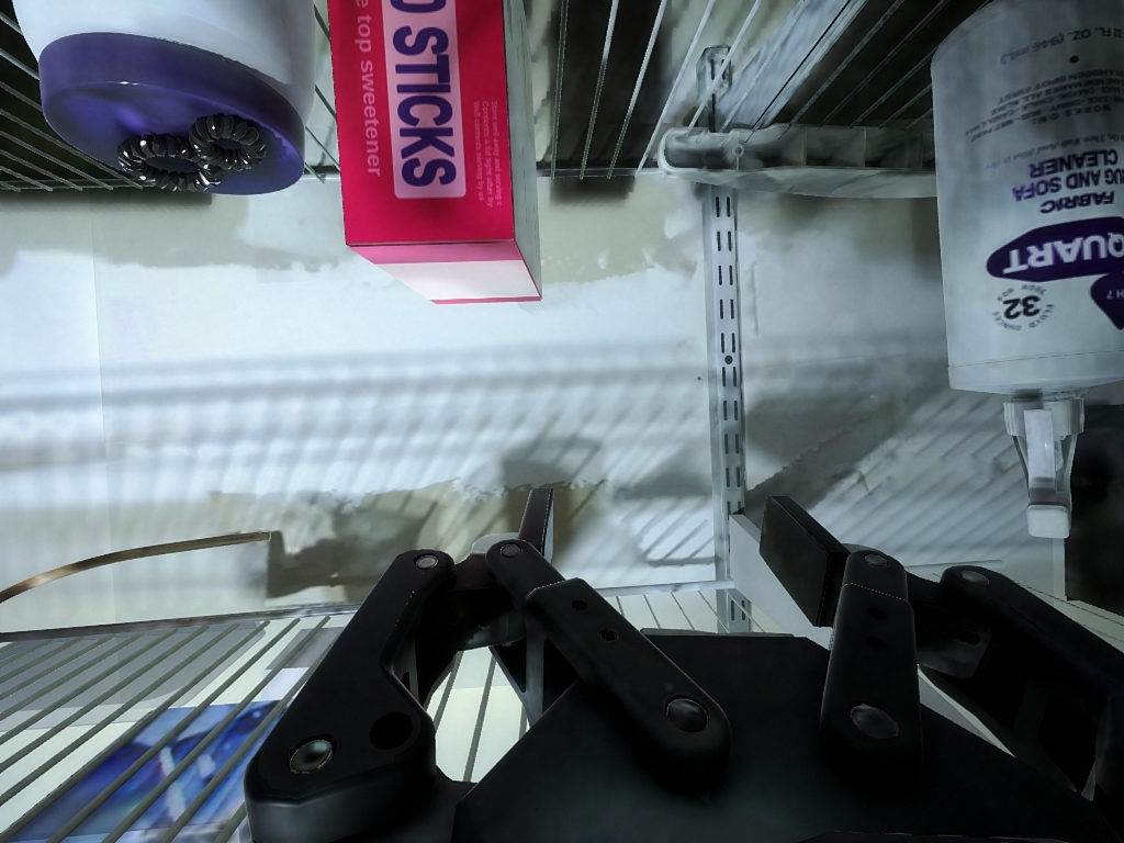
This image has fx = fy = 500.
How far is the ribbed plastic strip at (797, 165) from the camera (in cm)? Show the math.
True size ≈ 5.8 cm
Opposite edges: (796, 194), (799, 124)
Size in pixels = √((799 - 796)² + (194 - 124)²) = 70 px
Distance = focal length · true size / size in pixels = 500 · 5.8 / 70 = 41.4 cm
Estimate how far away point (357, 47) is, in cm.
17.8
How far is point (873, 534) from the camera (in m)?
0.497
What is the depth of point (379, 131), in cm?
18.0
